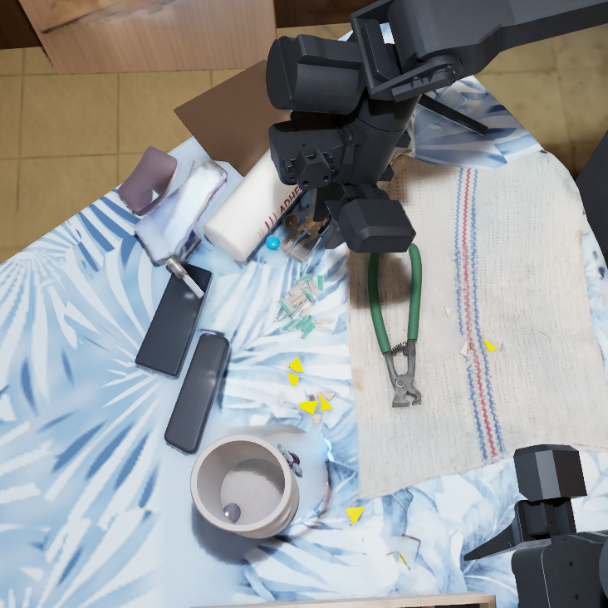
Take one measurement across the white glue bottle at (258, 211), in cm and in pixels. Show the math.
True size ≈ 5.8 cm
Endpoints: (234, 190), (274, 224)
Size in the image = √((274 - 234)² + (224 - 190)²) = 52 px
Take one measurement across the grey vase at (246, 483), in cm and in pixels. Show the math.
True size ≈ 8.6 cm
Endpoints: (231, 531), (261, 437)
Size in the image = √((261 - 231)² + (531 - 437)²) = 99 px
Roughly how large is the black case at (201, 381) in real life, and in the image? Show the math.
True size ≈ 12.8 cm
Endpoints: (179, 449), (217, 335)
Size in the image = √((217 - 179)² + (449 - 335)²) = 120 px
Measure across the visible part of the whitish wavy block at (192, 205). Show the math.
True size ≈ 13.3 cm
Endpoints: (150, 254), (224, 169)
Size in the image = √((224 - 150)² + (254 - 169)²) = 113 px
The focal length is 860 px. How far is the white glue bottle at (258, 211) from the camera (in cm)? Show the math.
Depth = focal length × true size / size in the image = 860 × 5.8 / 52 = 95.9 cm
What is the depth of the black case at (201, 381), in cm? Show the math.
Depth = focal length × true size / size in the image = 860 × 12.8 / 120 = 91.7 cm
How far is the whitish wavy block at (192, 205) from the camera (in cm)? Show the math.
Depth = focal length × true size / size in the image = 860 × 13.3 / 113 = 101.2 cm
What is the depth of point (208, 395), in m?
0.93
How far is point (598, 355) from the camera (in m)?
0.99
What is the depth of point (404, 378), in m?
0.95
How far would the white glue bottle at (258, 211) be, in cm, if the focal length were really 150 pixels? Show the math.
Depth = focal length × true size / size in the image = 150 × 5.8 / 52 = 16.7 cm
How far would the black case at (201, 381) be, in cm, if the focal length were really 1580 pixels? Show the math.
Depth = focal length × true size / size in the image = 1580 × 12.8 / 120 = 168.5 cm
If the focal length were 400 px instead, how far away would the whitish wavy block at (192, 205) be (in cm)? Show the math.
Depth = focal length × true size / size in the image = 400 × 13.3 / 113 = 47.1 cm
